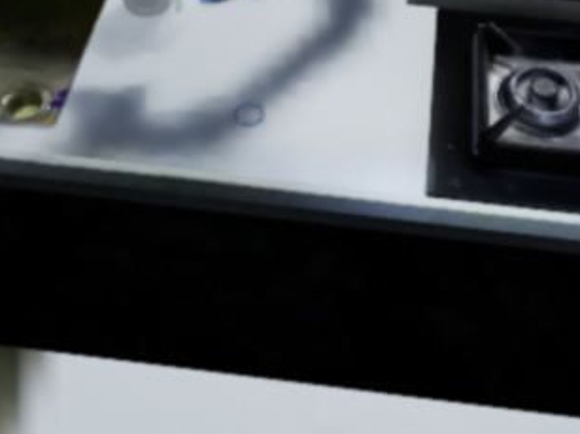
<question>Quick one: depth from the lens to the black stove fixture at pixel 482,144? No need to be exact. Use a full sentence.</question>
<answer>The depth of the black stove fixture at pixel 482,144 is 92cm.</answer>
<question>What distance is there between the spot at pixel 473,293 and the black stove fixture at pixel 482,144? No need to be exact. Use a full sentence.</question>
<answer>The black stove fixture at pixel 482,144 lies at a distance from the spot at pixel 473,293 of about 85cm.</answer>
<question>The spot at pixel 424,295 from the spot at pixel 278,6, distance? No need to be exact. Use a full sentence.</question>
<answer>Between the spot at pixel 424,295 and the spot at pixel 278,6, the distance is 87cm.</answer>
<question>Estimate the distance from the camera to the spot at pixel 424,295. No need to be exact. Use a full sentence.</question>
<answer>The spot at pixel 424,295 sits 169cm from the camera.</answer>
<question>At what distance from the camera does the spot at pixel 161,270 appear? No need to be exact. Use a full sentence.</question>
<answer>The image puts the spot at pixel 161,270 at a depth of 174cm.</answer>
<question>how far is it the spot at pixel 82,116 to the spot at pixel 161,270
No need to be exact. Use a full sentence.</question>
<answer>The direct distance between the spot at pixel 82,116 and the spot at pixel 161,270 works out to 78cm.</answer>
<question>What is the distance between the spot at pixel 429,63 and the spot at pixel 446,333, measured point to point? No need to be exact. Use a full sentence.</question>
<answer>The 3D distance between the spot at pixel 429,63 and the spot at pixel 446,333 comes to 80cm.</answer>
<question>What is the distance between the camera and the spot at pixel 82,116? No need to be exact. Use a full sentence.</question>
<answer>Relative to the camera, the spot at pixel 82,116 sits at a depth of 101cm.</answer>
